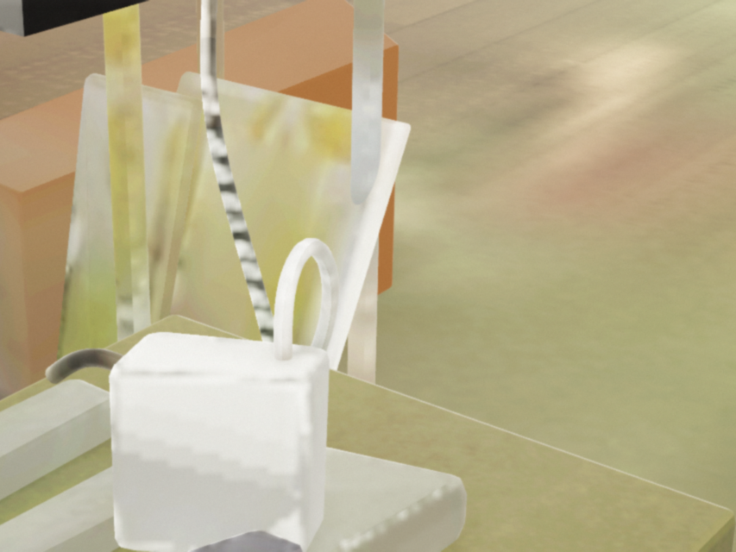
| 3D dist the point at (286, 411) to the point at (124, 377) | 5.3 cm |
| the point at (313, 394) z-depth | 54.0 cm |
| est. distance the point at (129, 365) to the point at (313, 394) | 5.9 cm |
